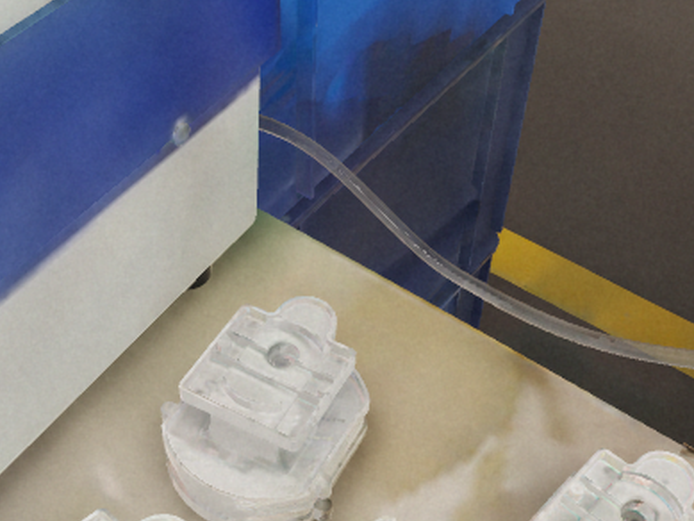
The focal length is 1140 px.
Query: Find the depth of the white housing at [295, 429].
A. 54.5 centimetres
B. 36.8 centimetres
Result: B. 36.8 centimetres
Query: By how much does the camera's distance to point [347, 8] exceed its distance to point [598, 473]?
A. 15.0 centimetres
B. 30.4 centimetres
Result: B. 30.4 centimetres
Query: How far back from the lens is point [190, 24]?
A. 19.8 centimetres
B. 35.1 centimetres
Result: B. 35.1 centimetres
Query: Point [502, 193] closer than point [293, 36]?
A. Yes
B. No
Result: B. No
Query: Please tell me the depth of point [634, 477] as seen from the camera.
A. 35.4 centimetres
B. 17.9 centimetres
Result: A. 35.4 centimetres
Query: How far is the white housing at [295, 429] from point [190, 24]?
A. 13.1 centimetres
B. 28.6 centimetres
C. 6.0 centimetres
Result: A. 13.1 centimetres
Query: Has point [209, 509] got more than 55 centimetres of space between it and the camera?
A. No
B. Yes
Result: A. No
